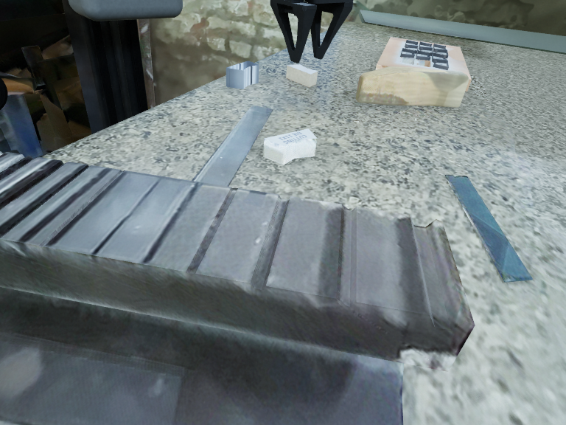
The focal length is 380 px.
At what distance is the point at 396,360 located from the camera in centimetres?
13.2

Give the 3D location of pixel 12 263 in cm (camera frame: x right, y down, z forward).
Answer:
(-9.7, 1.8, 13.6)

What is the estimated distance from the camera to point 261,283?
12.5 centimetres

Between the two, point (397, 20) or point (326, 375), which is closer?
point (326, 375)

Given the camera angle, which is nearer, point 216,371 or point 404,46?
point 216,371

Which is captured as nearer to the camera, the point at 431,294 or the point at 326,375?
the point at 431,294

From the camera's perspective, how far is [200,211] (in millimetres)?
152

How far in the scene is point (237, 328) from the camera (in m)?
0.14

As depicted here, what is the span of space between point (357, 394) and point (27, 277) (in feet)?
0.44

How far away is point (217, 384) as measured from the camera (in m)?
0.15

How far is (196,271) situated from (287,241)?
0.04m

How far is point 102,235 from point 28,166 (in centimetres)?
6.6

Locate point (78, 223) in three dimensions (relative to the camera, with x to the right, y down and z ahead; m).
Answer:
(-0.075, 0.004, 0.139)

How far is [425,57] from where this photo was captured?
635 mm

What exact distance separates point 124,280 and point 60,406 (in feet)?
0.19

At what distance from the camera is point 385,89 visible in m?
0.47

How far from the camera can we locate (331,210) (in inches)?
6.29
